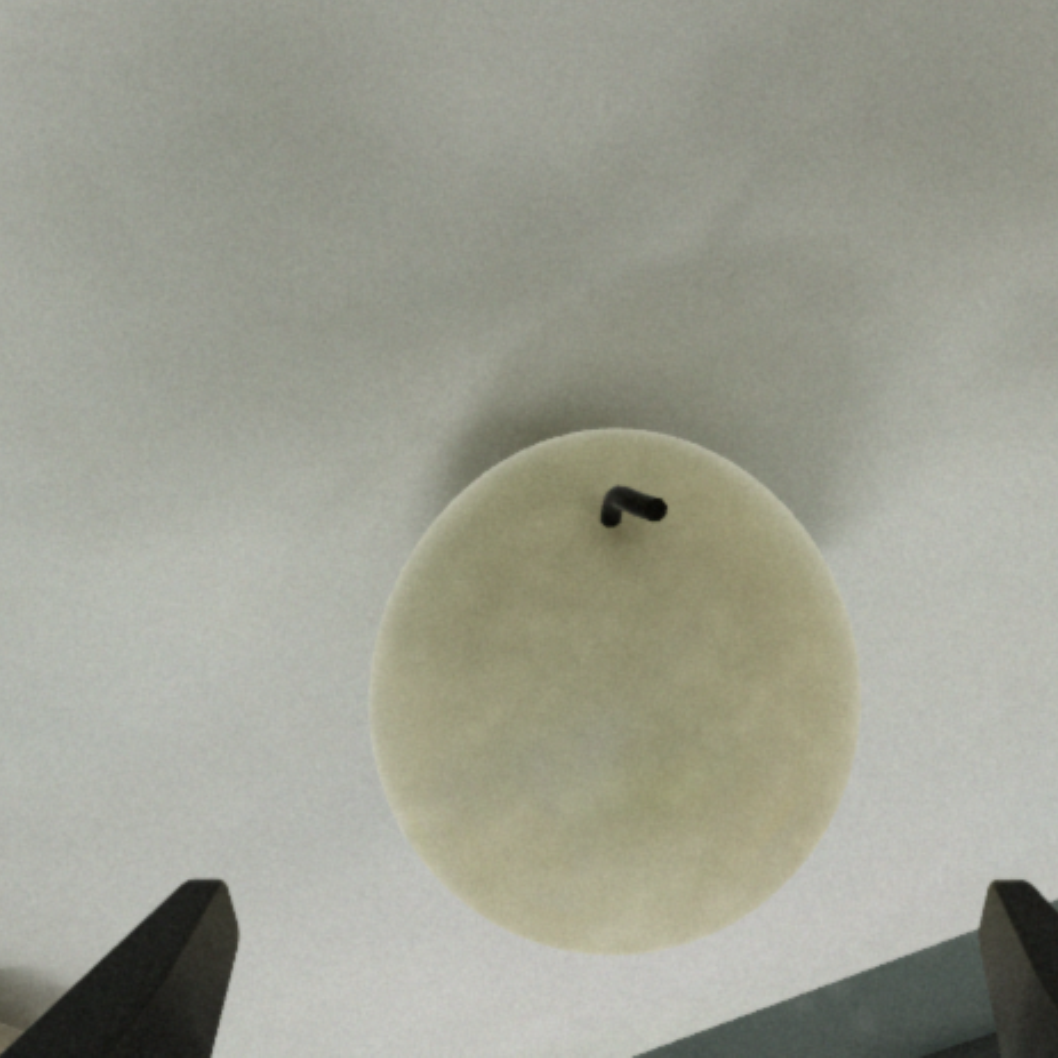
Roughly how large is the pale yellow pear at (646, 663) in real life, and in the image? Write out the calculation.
Real size ≈ 6.9 cm
Edge pixels: (434, 877), (794, 516)
Apparent size = sqrt((794 - 434)^2 + (877 - 516)^2) = 510 px
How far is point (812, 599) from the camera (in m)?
0.14
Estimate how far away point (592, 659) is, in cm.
12.2
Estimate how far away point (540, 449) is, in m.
0.14
